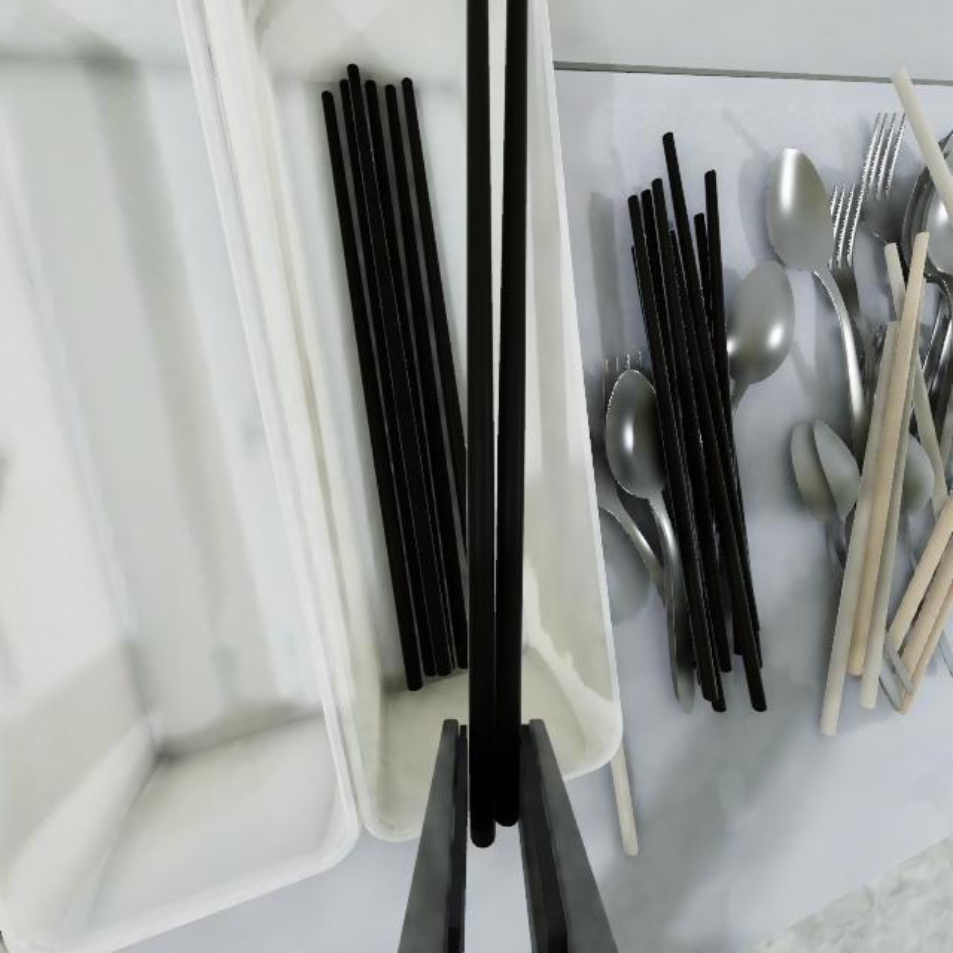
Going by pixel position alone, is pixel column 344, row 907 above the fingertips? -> no
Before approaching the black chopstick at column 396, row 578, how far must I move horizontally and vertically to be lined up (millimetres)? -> left by 38 mm / up by 34 mm
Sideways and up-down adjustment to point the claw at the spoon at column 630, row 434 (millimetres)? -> right by 69 mm / up by 94 mm
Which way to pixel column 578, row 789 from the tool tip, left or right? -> right
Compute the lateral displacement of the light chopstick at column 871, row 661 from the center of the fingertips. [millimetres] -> right by 222 mm
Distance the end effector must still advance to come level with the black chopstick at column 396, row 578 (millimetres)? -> around 64 mm
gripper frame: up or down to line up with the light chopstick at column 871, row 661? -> down
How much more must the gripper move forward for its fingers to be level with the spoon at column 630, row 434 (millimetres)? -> around 96 mm
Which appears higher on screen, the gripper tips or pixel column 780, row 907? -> the gripper tips
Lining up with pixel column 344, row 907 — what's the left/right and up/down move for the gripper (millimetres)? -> left by 65 mm / down by 121 mm
